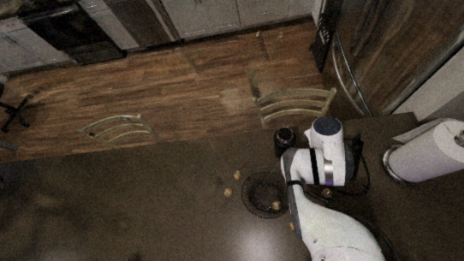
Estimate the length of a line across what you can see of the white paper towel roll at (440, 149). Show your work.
Physical size ≈ 16.9 cm
Edge pixels: (433, 120), (447, 173)
Size in the image = √((447 - 433)² + (173 - 120)²) = 55 px
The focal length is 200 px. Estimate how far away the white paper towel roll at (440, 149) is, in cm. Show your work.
Distance from the camera = focal length · physical size / size in the image = 200 · 16.9 / 55 = 61.5 cm
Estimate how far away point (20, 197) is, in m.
1.14
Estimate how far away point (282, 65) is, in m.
2.37
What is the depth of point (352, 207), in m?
0.81
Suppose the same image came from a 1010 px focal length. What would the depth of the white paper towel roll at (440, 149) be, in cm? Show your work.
Distance from the camera = focal length · physical size / size in the image = 1010 · 16.9 / 55 = 310.3 cm
